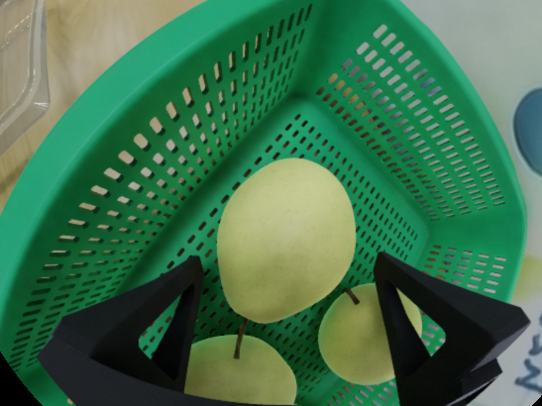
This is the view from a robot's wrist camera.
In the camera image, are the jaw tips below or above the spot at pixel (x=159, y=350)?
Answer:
above
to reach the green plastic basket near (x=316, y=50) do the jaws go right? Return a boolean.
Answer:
true
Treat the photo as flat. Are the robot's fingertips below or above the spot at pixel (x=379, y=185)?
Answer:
below
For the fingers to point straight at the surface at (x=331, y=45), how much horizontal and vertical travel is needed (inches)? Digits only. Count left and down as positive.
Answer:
(-1.1, -4.4)
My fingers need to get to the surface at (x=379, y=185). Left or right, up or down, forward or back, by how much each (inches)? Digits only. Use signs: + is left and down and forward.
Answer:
(-3.2, -0.1, 3.6)
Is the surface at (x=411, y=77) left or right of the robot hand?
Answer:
right
